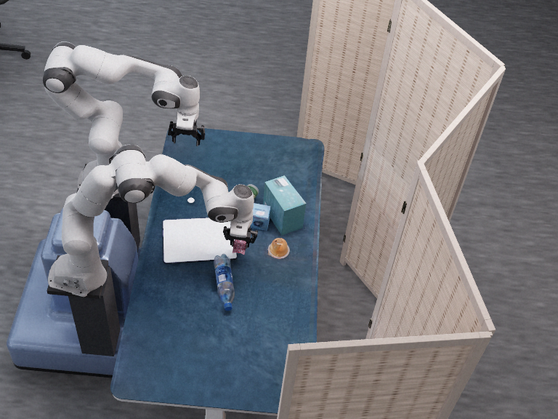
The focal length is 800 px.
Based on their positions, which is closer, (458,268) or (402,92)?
(458,268)

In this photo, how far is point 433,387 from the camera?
2.186 metres

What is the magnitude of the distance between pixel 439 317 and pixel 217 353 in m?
1.002

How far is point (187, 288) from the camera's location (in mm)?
3172

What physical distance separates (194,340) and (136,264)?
2.267 feet

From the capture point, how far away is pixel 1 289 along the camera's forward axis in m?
3.975

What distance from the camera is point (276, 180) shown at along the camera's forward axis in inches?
131.78

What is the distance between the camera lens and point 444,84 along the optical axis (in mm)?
2928

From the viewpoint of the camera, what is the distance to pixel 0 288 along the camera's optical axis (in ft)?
13.058

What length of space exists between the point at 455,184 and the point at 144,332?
1.291 meters

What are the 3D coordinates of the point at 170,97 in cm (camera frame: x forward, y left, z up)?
(300.6, 40.7, 41.8)

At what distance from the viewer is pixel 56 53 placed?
2.959m

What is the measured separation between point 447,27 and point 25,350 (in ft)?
7.322

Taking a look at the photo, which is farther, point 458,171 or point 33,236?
point 33,236

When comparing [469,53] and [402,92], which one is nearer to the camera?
[469,53]

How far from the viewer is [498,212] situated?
14.822 feet

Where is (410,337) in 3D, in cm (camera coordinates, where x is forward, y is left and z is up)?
(195.6, -32.2, -31.3)
